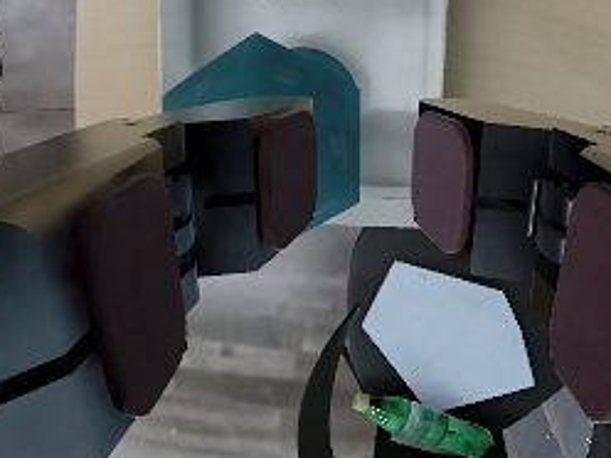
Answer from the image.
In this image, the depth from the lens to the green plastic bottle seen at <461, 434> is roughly 85.3 cm.
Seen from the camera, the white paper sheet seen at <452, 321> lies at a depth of 83.2 cm.
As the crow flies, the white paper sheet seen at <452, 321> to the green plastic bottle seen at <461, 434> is 21.8 cm.
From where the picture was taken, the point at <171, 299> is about 7.3 cm away.
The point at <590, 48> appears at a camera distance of 31.9 cm.
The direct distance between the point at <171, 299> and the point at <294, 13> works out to 29.9 cm.
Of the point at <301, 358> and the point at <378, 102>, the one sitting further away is the point at <301, 358>.
